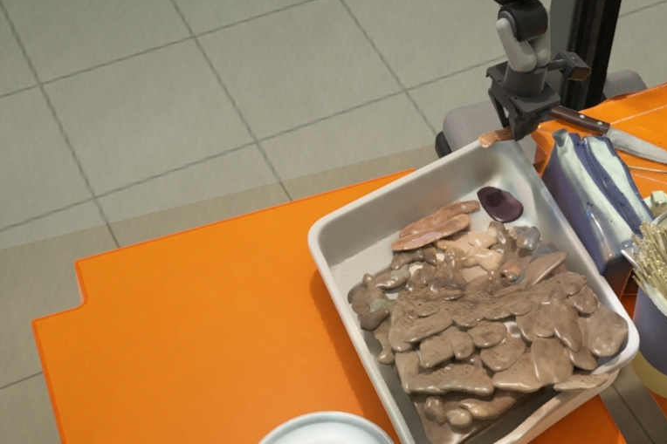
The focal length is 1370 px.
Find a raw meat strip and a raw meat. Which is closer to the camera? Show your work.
Raw meat strip: pixel (471, 205), depth ≈ 207.4 cm
Raw meat: pixel (459, 340), depth ≈ 182.3 cm
Depths: 182.3 < 207.4
Closer to the camera: raw meat
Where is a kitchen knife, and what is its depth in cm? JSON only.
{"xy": [608, 131], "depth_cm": 219.0}
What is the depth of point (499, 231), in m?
2.04
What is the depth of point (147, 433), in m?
1.81
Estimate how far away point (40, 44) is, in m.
3.27
